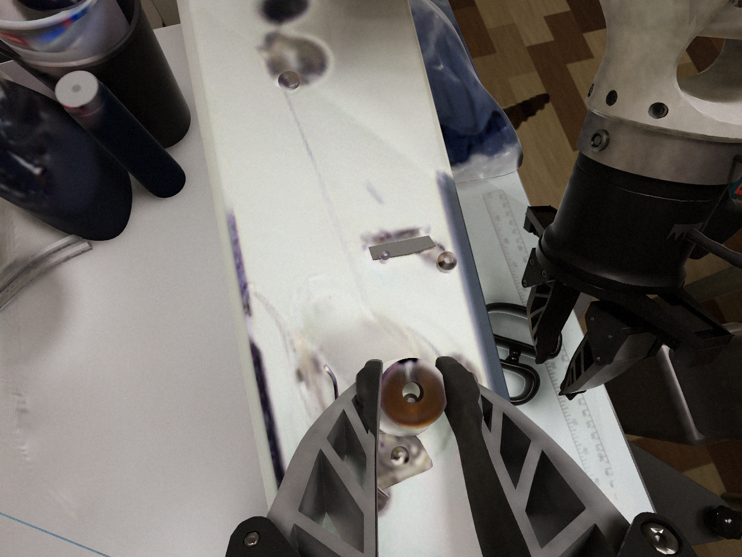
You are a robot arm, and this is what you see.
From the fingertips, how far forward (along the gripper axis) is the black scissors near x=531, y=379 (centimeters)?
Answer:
16.9 centimeters
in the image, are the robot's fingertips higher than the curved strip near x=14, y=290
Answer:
No
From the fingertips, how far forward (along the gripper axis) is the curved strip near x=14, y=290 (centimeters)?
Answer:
22.8 centimeters
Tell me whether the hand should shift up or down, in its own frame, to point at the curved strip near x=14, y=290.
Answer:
Down
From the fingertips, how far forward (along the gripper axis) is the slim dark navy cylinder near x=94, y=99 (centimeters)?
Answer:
21.4 centimeters
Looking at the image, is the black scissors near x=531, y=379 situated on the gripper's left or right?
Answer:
Right
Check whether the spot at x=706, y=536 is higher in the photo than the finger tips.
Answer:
No
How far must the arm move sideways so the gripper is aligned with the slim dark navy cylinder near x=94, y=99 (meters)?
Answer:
Left by 0.207 meters
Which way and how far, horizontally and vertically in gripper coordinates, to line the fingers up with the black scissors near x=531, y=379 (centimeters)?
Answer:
Right by 12.7 centimeters; down by 15.8 centimeters
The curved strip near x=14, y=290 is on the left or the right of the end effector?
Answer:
Left
